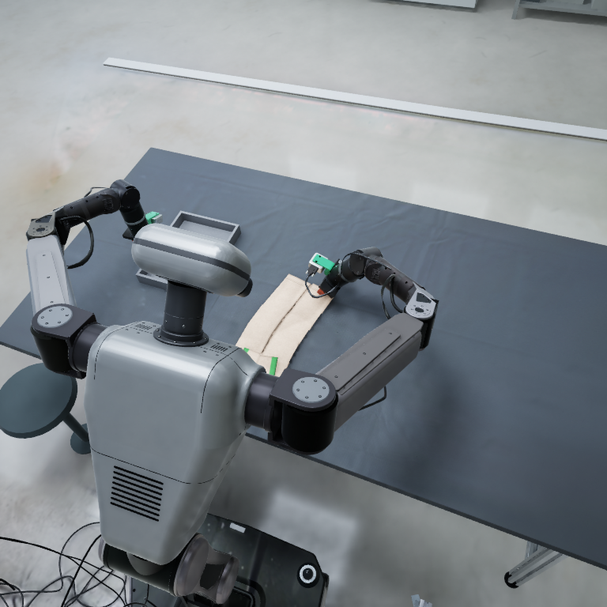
- What's the distance from my viewpoint to the spot at (416, 164)? A rough figure will do. Use a full sentence.
- From the lens, the spot at (416, 164) is about 321 centimetres away.
- What's the distance from my viewpoint to the spot at (239, 495)? A rough figure will do. Use a full sentence.
- From the lens, the spot at (239, 495) is about 215 centimetres away.
- What's the distance from my viewpoint to the spot at (65, 502)? A rough figure will do. Use a full sentence.
- From the lens, the spot at (65, 502) is about 219 centimetres away.
- What's the distance from my viewpoint to the spot at (504, 556)? A rough figure will do. Use a full sentence.
- From the lens, the spot at (504, 556) is about 195 centimetres away.
- What's the distance from my viewpoint to the spot at (287, 465)? A rough figure will do. Use a full sentence.
- From the lens, the spot at (287, 465) is about 221 centimetres away.
- What's the distance from my viewpoint to the spot at (577, 269)? A rough figure will do. Use a full sentence.
- From the lens, the spot at (577, 269) is about 154 centimetres away.
